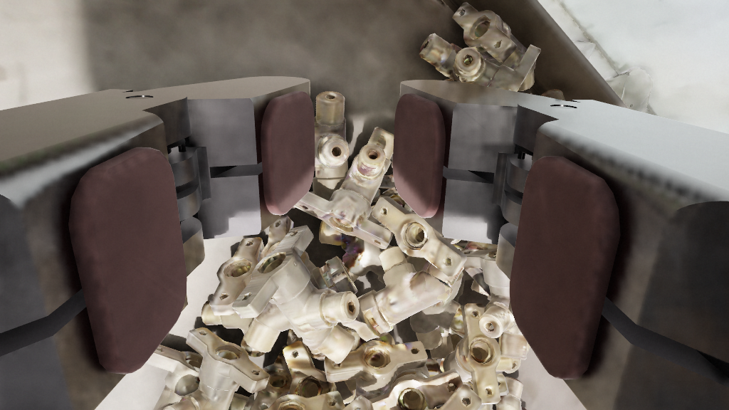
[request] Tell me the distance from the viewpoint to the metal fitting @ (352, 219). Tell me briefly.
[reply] Its depth is about 0.158 m.
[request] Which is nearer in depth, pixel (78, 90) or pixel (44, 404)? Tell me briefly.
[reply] Pixel (44, 404) is in front.
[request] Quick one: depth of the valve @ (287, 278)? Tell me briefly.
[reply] The valve @ (287, 278) sits about 0.136 m away.
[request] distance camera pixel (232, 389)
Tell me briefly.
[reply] Roughly 0.161 m.
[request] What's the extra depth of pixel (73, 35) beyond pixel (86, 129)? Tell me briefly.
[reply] 0.085 m, approximately.
